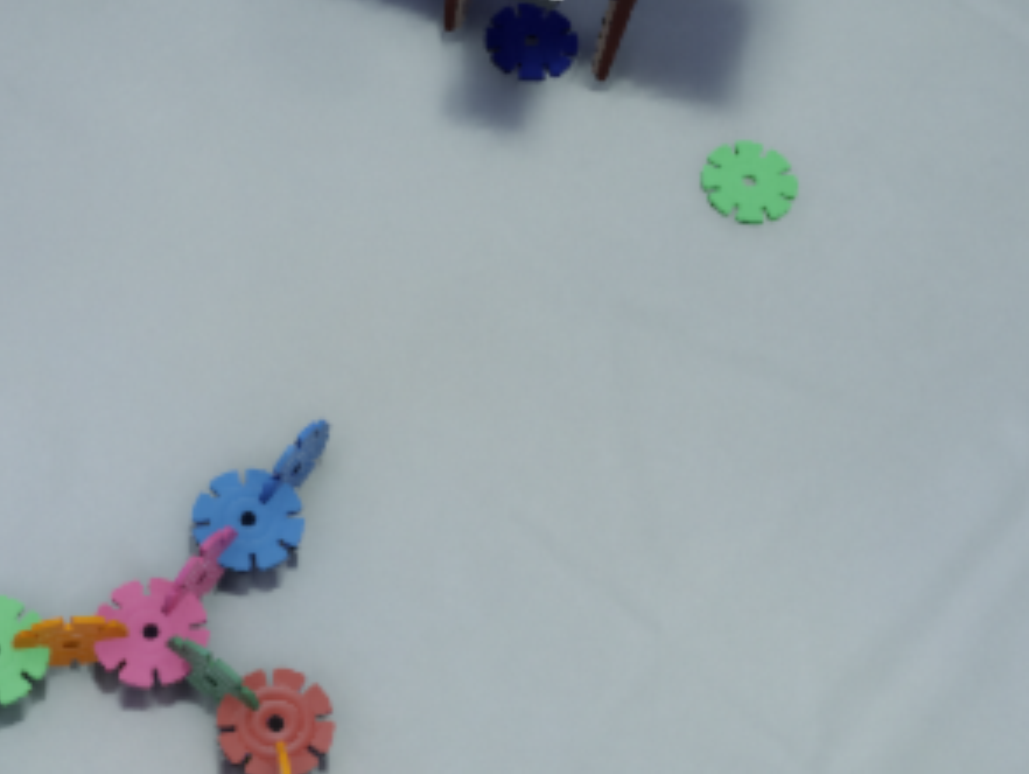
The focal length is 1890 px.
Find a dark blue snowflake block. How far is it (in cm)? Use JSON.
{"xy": [523, 22], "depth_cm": 65.9}
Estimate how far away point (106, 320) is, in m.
0.597
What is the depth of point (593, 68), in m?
0.642
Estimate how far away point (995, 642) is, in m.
0.573
